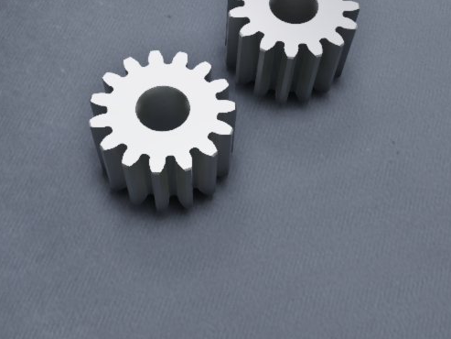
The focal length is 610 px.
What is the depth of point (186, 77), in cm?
18.1
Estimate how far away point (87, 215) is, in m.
0.19
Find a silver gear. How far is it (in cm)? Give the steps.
Pixel: (141, 142)
Endpoints: (89, 126), (234, 136)
Span in the image = √((234 − 89)² + (136 − 126)²) = 145 px
Physical span ≈ 4.0 cm
Depth = focal length × physical span / span in the image = 610 × 4.0 / 145 = 16.8 cm
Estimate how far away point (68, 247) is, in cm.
18.2
